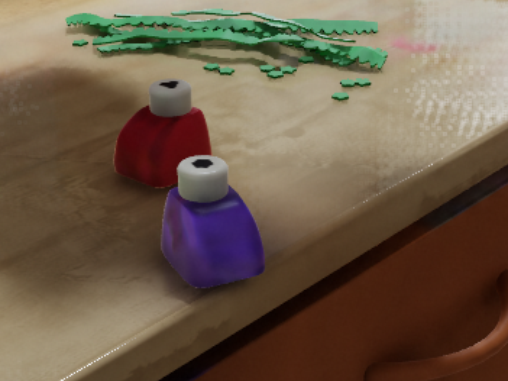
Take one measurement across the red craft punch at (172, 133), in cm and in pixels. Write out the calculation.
Real size ≈ 3.4 cm
Opposite edges: (140, 182), (192, 103)
Size in the image = √((192 − 140)² + (182 − 103)²) = 95 px
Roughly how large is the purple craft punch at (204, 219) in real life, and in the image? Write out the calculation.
Real size ≈ 4.0 cm
Opposite edges: (189, 157), (221, 283)
Size in the image = √((221 − 189)² + (283 − 157)²) = 130 px
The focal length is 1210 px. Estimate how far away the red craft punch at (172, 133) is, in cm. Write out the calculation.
Distance from the camera = focal length × real size ÷ size in the image = 1210 × 3.4 ÷ 95 = 43.3 cm
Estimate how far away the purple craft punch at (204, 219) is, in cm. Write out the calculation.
Distance from the camera = focal length × real size ÷ size in the image = 1210 × 4.0 ÷ 130 = 37.2 cm
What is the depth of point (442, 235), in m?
0.443
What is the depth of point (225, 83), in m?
0.521
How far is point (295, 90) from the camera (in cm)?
50.9
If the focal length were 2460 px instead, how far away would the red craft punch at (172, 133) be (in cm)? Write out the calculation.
Distance from the camera = focal length × real size ÷ size in the image = 2460 × 3.4 ÷ 95 = 88.0 cm
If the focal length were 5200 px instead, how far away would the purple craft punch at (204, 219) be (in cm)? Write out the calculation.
Distance from the camera = focal length × real size ÷ size in the image = 5200 × 4.0 ÷ 130 = 160.0 cm
